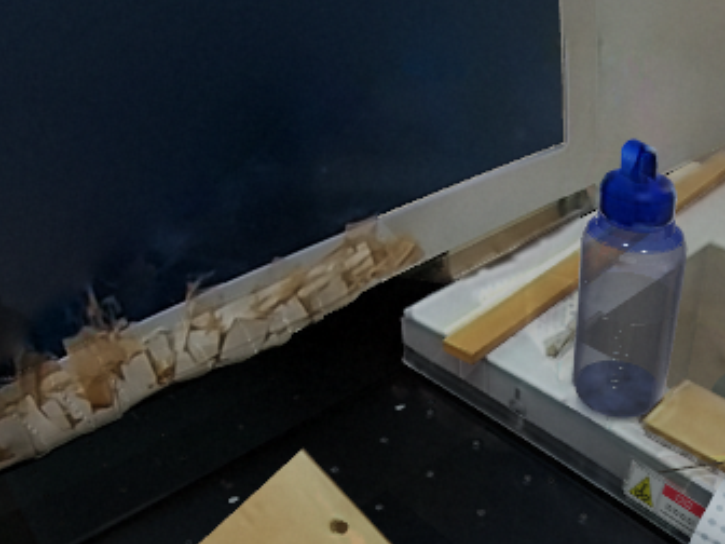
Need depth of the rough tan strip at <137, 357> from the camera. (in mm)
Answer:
The rough tan strip at <137, 357> sits 687 millimetres from the camera.
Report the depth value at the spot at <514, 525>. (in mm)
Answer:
The spot at <514, 525> sits 726 millimetres from the camera.
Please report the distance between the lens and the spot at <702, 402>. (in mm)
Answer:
The spot at <702, 402> has a depth from the camera of 685 millimetres.
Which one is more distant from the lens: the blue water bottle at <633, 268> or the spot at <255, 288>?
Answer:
Ranking the blue water bottle at <633, 268> and the spot at <255, 288> by depth, the farther comes out as the spot at <255, 288>.
